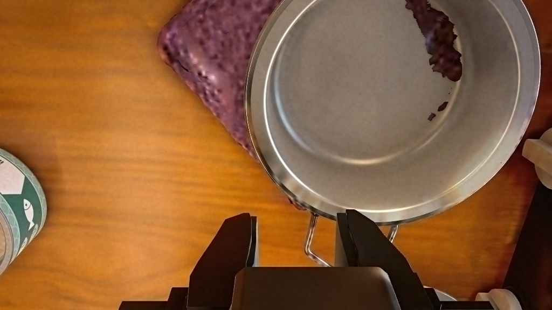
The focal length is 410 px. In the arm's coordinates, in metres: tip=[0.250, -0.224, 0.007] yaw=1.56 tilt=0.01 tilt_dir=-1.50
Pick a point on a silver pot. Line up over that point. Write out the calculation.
Silver pot: pixel (343, 133)
Where the gripper would land: (291, 173)
Error right in the image ≈ 0.023 m
Error up in the image ≈ 0.020 m
Image right, in the arm's axes = (cos(yaw), sin(yaw)) = (cos(1.56), sin(1.56)) = (0.011, 1.000)
Image up, in the arm's axes = (-sin(yaw), cos(yaw)) = (-1.000, 0.011)
Move = error right × image right + error up × image up = 0.023 × (0.011, 1.000) + 0.020 × (-1.000, 0.011) = (-0.020, 0.023) m
New position = tip + move = (0.250, -0.224) + (-0.020, 0.023) = (0.230, -0.201) m
Distance to move = √((-0.020)² + 0.023²) = 0.030 m
Lined up before moving (within 0.02 m)? 0.030 ≥ 0.02, so no
